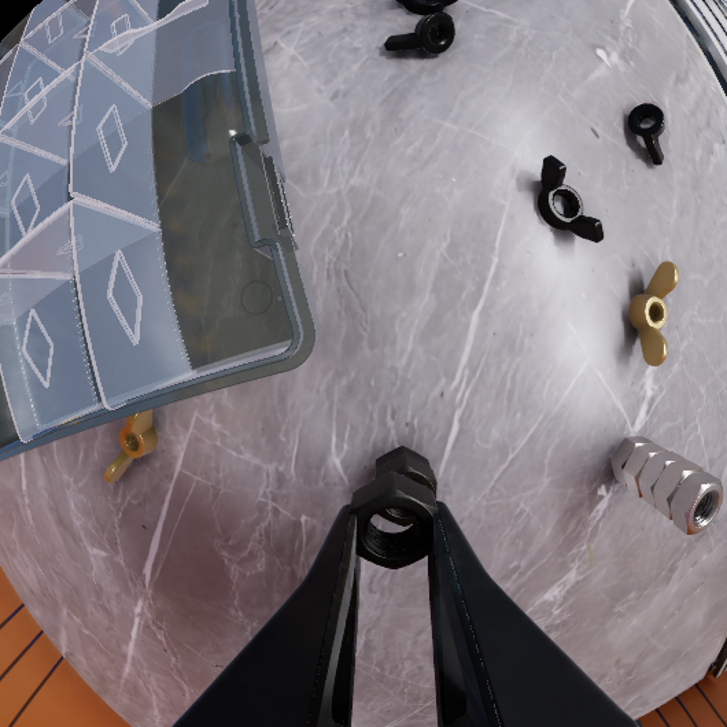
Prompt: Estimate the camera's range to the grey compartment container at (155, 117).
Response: From the lens, the grey compartment container at (155, 117) is about 13.5 centimetres away.

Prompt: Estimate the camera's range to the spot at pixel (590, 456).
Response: From the lens, the spot at pixel (590, 456) is about 14.9 centimetres away.

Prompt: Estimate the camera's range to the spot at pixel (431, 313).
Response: From the lens, the spot at pixel (431, 313) is about 14.5 centimetres away.

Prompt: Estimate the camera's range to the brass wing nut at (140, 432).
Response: From the lens, the brass wing nut at (140, 432) is about 14.5 centimetres away.

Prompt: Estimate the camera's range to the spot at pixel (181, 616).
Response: From the lens, the spot at pixel (181, 616) is about 17.2 centimetres away.

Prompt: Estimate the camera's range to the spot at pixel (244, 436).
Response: From the lens, the spot at pixel (244, 436) is about 15.4 centimetres away.

